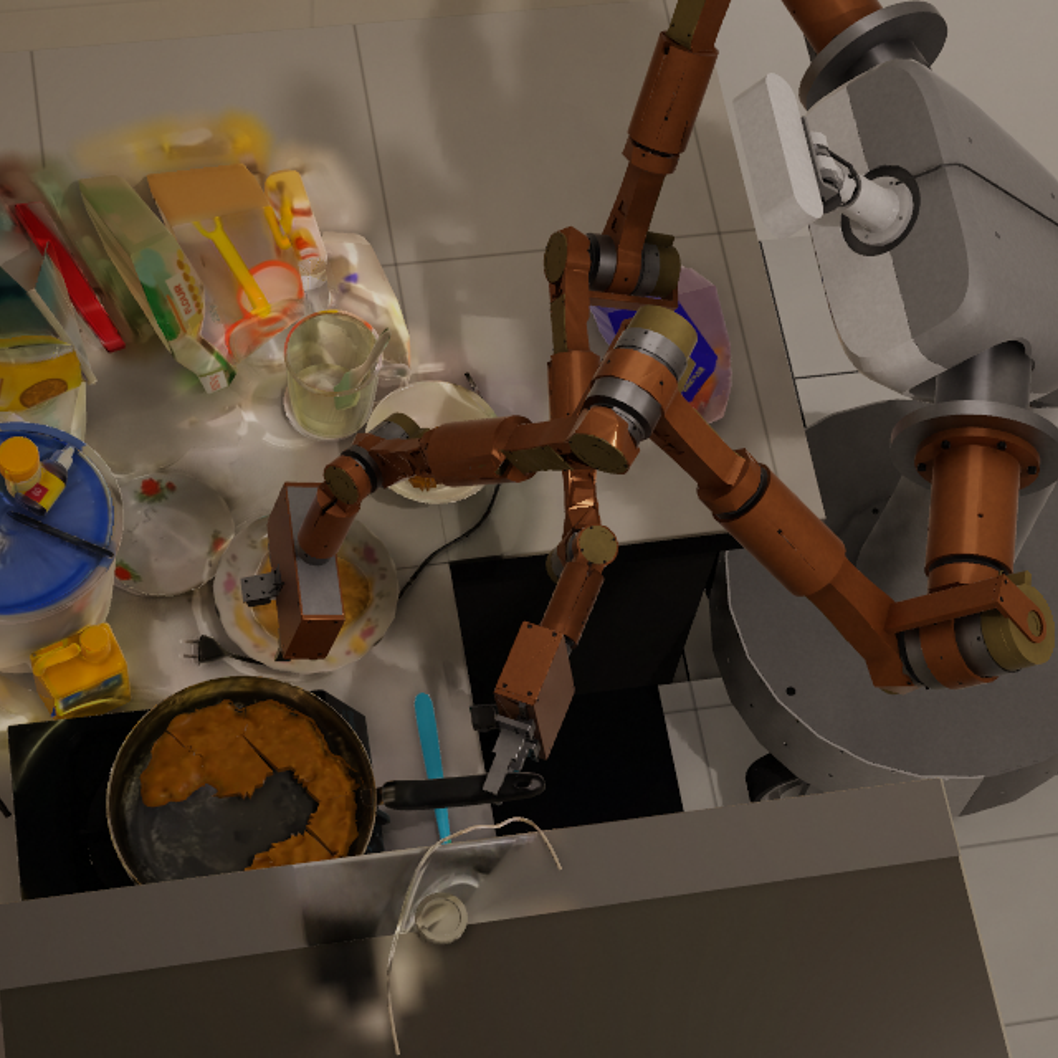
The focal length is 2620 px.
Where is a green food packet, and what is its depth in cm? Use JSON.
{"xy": [184, 295], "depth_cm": 292.6}
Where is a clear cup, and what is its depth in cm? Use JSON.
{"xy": [339, 417], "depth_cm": 297.0}
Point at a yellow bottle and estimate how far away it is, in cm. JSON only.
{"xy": [103, 690], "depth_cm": 279.8}
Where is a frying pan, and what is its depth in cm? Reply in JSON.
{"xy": [184, 850], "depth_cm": 264.7}
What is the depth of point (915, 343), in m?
2.447
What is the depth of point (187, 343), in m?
2.942
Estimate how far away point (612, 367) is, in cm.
222.8
